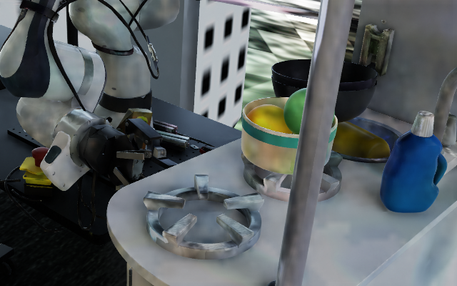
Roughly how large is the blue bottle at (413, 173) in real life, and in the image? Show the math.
Real size ≈ 10.1 cm
Edge pixels: (400, 213), (426, 137)
Size in the image = √((426 - 400)² + (213 - 137)²) = 80 px
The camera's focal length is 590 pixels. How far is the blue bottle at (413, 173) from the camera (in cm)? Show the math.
Depth = focal length × real size / size in the image = 590 × 10.1 / 80 = 74.5 cm
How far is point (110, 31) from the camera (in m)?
1.24
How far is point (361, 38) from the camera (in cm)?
101.7
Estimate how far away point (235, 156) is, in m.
0.84
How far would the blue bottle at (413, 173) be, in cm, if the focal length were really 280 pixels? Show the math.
Depth = focal length × real size / size in the image = 280 × 10.1 / 80 = 35.4 cm
